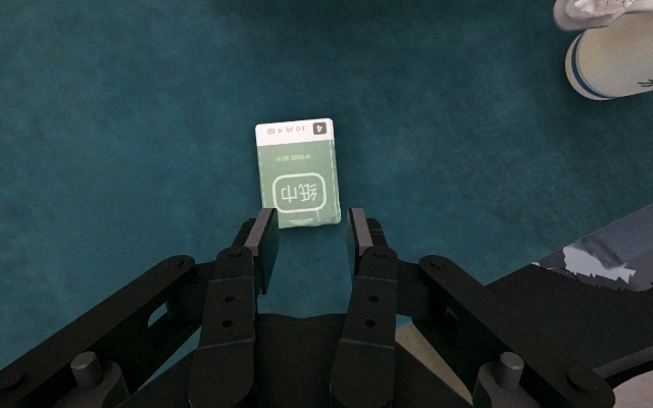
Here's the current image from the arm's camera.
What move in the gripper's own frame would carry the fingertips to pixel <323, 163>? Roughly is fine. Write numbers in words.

right zero inches / up zero inches / forward three inches

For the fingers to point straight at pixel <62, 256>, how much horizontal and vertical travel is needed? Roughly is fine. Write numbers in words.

left eight inches / down three inches

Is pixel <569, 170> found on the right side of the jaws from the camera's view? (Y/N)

Y

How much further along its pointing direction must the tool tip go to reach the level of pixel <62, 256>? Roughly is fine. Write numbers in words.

three inches

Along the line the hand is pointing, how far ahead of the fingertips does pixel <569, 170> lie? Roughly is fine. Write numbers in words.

four inches

